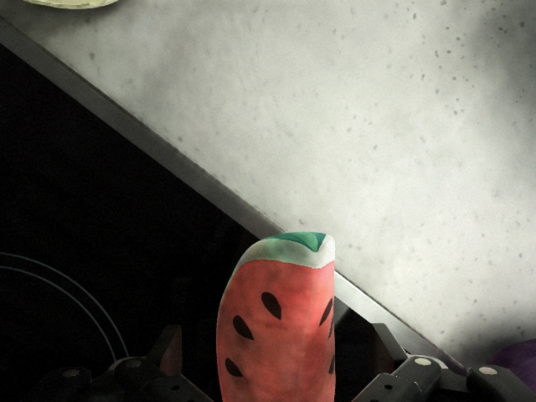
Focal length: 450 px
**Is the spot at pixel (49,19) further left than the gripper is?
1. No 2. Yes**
2

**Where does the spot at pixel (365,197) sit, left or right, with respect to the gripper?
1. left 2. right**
2

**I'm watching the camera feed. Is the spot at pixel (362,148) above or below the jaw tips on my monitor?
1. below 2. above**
2

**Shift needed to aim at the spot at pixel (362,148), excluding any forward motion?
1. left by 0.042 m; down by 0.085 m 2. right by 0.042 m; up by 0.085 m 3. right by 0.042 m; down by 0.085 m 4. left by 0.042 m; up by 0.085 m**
2

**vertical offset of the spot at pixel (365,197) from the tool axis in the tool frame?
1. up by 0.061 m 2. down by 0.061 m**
1

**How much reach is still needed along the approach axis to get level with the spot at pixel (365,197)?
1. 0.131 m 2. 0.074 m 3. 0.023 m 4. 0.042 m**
3

